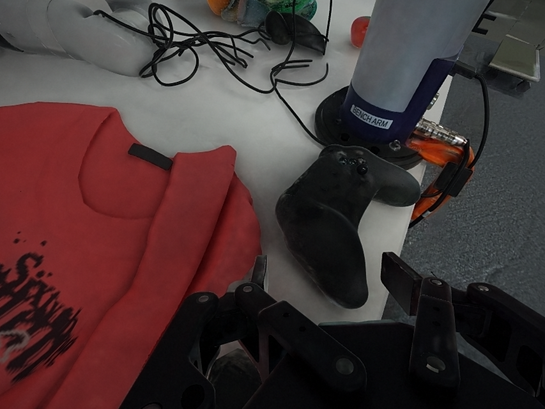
1. Is the point at (297,379) or the black game controller at (329,236) the nearer one?
point at (297,379)
2. Check: the point at (302,374) nearer than 4 in to camera? (yes/no)
yes
3. Quick check: how far is the black game controller at (329,236) from the point at (302,374) in inches?
4.4
4. What's the camera's distance to the point at (76,351) in inches?
6.5
5. From the camera, how far is the point at (499,253) in inches?
40.0
6. i need the depth for the point at (292,362)
Report lengths in inches.
3.0
7. Next, the distance between the point at (86,285) and the point at (297,379). Report lengths in inches.
8.0
